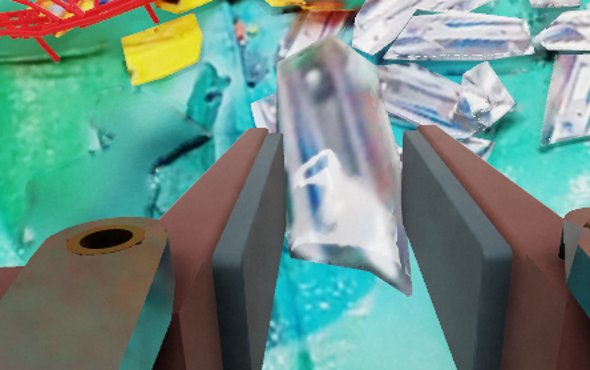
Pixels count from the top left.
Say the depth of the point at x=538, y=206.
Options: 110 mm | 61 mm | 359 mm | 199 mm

61 mm

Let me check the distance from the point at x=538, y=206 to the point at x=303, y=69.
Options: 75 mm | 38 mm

75 mm

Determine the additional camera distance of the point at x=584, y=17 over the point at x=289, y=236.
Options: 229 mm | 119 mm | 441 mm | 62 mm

119 mm

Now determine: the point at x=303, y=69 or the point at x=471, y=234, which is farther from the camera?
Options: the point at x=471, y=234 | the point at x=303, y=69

the point at x=303, y=69

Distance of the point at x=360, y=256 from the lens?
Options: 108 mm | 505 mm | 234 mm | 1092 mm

108 mm

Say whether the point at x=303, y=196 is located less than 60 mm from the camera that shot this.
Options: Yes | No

No

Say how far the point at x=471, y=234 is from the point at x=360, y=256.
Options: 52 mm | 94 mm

52 mm

